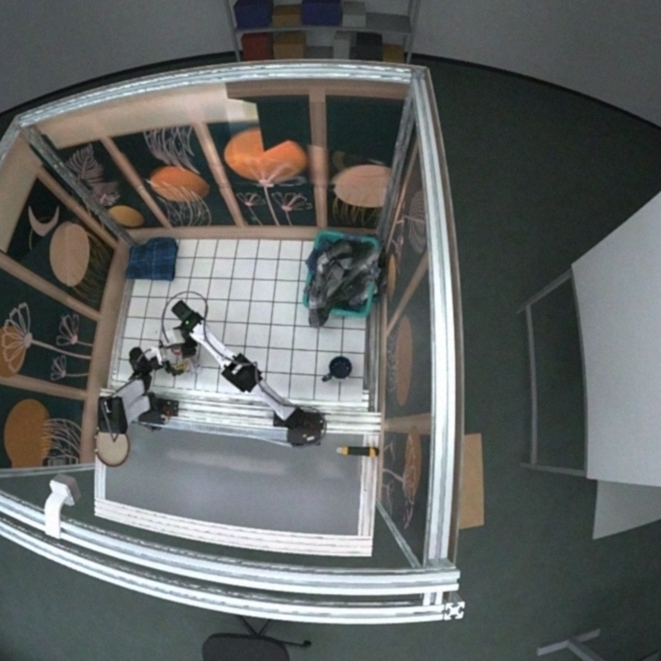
Tell me which of the surface at (382, 184) and the surface at (357, 421) sits nearer to the lens. surface at (382, 184)
Can you tell how far the plaid cloth seen at (338, 287) is from the camera? (Unit: metres) 1.41
Straight-line distance, the surface at (505, 373) to the dark blue mug seen at (343, 369)? (Unit: metres) 1.36
What's the distance from my viewpoint to the dark blue mug seen at (343, 369)? (Unit: metres) 1.46
If you stretched a string from the plaid cloth seen at (338, 287) straight to the surface at (382, 184), how long would it be? (Unit: metres) 0.43
Compare the surface at (505, 373) with the surface at (368, 254): which one is closer to the camera? surface at (368, 254)
